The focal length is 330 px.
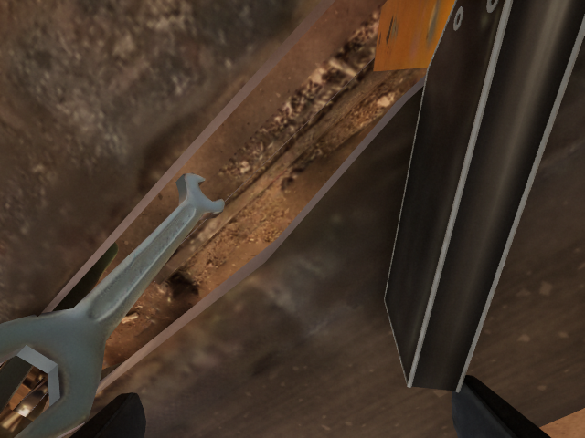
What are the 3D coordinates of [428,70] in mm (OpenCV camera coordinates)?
(38, -41, 91)

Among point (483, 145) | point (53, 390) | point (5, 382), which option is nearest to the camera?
point (483, 145)

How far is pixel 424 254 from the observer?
8.4 cm

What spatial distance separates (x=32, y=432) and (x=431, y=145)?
0.17 metres

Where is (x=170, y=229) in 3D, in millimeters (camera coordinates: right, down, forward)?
(-91, 8, 245)

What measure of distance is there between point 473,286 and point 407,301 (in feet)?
0.08

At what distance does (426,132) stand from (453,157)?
2.2cm

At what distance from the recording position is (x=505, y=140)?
62 mm

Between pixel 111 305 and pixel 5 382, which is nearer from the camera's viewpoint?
pixel 111 305

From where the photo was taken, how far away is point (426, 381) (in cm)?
8.8

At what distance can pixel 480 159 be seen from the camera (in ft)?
0.21

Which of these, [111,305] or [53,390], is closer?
[53,390]

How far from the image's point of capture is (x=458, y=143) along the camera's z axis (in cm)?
6.8

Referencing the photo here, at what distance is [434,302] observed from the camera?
78mm

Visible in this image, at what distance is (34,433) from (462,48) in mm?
180

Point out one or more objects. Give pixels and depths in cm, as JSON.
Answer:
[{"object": "open end wrench", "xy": [71, 350], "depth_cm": 14.5}]

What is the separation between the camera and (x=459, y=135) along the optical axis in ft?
0.22

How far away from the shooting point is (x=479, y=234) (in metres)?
0.07
